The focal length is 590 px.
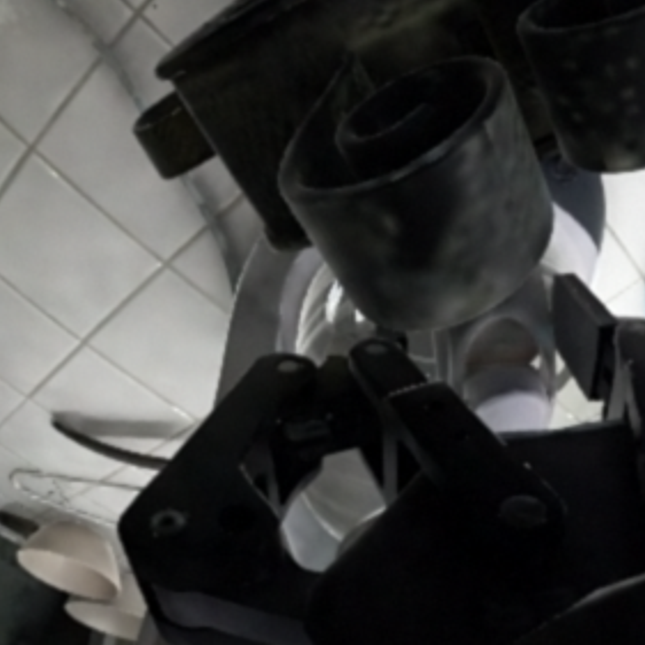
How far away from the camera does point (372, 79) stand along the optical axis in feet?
0.316

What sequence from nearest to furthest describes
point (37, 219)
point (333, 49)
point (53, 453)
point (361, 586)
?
point (361, 586)
point (333, 49)
point (37, 219)
point (53, 453)

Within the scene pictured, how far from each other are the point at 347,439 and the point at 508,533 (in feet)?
0.191

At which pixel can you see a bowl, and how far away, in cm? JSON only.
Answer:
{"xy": [65, 563], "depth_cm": 65.5}

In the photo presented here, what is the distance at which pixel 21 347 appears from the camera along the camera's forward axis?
1.421 ft

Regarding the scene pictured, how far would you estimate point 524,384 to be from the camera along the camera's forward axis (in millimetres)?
143

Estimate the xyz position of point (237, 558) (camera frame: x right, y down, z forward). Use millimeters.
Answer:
(-12, 33, 77)

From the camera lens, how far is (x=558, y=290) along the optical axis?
6.19 inches

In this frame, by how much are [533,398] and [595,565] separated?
7.8cm

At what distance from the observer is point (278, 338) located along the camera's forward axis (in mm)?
310

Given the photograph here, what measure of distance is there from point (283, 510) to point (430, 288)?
7.5cm

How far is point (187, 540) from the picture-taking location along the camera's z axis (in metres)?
0.078

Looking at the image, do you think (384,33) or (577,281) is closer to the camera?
(384,33)

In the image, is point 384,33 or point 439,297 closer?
point 439,297

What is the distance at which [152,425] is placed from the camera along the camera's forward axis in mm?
482

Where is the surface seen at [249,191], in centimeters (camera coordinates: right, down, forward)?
(-1.6, -2.8, 12.5)

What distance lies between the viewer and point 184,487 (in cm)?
8.8

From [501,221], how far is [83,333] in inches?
16.16
